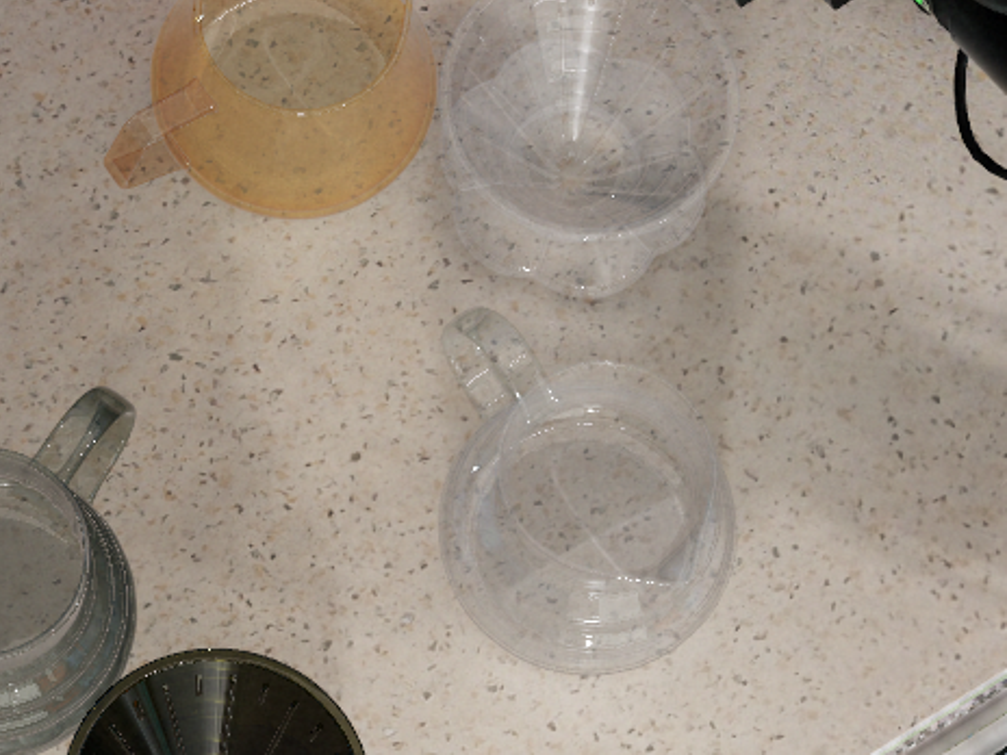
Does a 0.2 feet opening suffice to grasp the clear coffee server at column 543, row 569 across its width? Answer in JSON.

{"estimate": false}

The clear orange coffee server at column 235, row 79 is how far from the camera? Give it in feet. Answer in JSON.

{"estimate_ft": 7.4}

